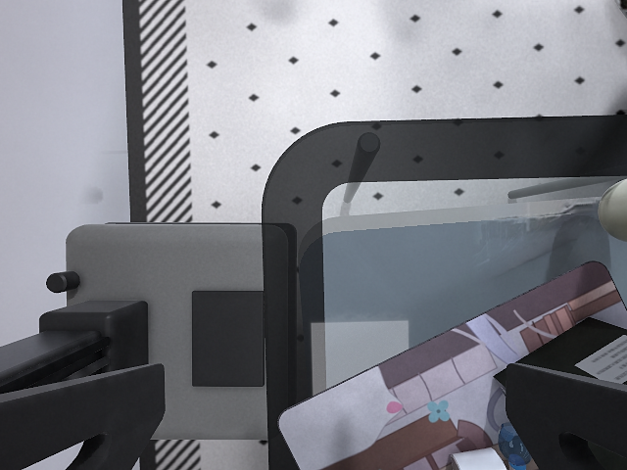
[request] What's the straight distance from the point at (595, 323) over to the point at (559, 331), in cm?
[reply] 2.9 centimeters
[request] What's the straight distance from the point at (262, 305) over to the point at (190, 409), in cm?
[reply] 27.0 centimeters
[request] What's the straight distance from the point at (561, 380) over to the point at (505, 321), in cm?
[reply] 23.9 centimeters
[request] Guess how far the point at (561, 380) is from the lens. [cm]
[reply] 4.1 centimeters
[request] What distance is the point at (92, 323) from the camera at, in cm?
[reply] 44.3 centimeters
